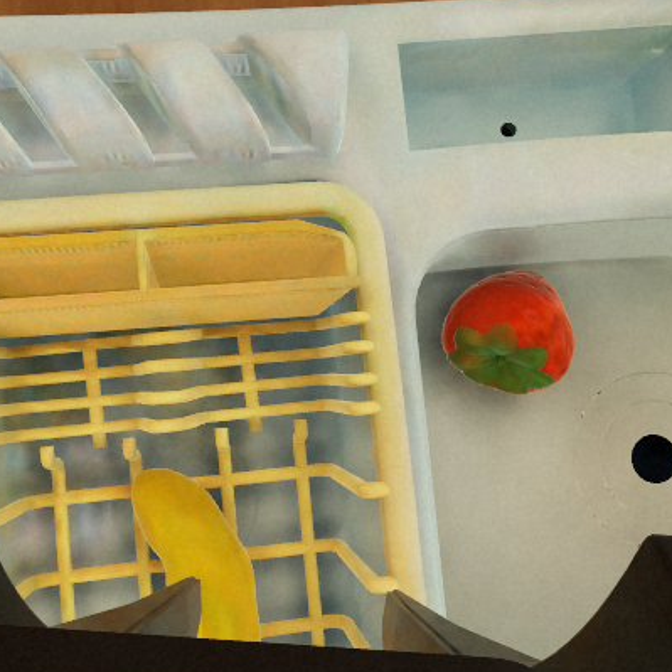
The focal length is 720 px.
> How far ahead of the fingertips, along the gripper's axis, is the red strawberry located at 511,324? Tell me briefly.
8.7 cm ahead.
> side-to-side offset of the yellow dish rack located at 21,285 from fingertips
Tell me briefly.
8.3 cm to the left, more or less.
> If I'm looking through this camera, how far away is the yellow dish rack located at 21,285? Tell me briefly.
I'd estimate 21.0 cm.
> Is the separation between the spot at 59,49 and the tool tip below 6 cm?
no
